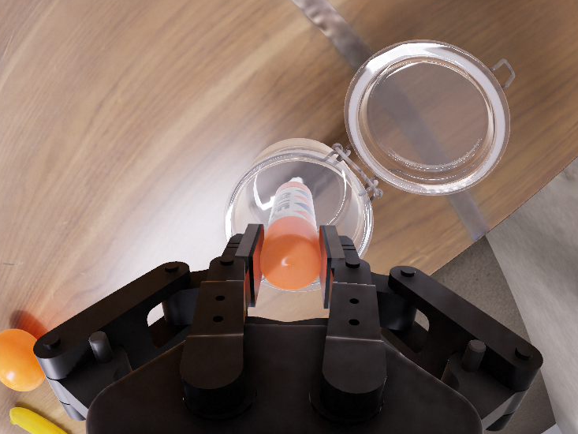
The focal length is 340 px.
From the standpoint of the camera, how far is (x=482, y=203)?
247 mm

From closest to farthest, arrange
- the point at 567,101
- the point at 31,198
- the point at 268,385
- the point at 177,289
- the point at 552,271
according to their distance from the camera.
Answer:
the point at 268,385, the point at 177,289, the point at 567,101, the point at 31,198, the point at 552,271

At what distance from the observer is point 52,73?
0.723 feet

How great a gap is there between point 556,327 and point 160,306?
116.4cm

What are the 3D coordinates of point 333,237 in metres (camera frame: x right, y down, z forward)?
(0.018, 0.008, 0.138)

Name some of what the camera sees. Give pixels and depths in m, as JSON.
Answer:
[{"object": "glue stick", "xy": [292, 201], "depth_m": 0.187}, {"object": "orange cylinder", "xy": [293, 259], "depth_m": 0.142}, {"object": "clear jar", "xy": [438, 123], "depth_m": 0.153}, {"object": "yellow banana", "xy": [40, 430], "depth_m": 0.351}]

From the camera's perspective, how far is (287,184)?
230mm

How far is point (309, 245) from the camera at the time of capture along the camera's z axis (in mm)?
140

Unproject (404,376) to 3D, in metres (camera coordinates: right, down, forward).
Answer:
(0.025, 0.034, 0.064)

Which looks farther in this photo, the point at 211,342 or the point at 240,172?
the point at 240,172

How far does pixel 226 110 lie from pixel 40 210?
20.2 centimetres

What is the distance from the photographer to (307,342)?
0.076 metres

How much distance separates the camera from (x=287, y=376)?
65 millimetres

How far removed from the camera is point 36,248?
0.899ft

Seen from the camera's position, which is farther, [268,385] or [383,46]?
[383,46]

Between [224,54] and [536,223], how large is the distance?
0.739 metres

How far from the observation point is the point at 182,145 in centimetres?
24.1

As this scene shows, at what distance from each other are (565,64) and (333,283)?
0.292 metres
